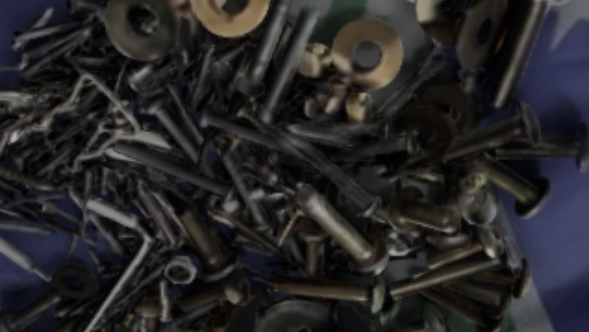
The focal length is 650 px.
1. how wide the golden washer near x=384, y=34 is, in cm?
1.6 cm
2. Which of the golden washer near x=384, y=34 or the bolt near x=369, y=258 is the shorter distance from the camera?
the golden washer
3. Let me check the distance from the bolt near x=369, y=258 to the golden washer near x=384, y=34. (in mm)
62 mm
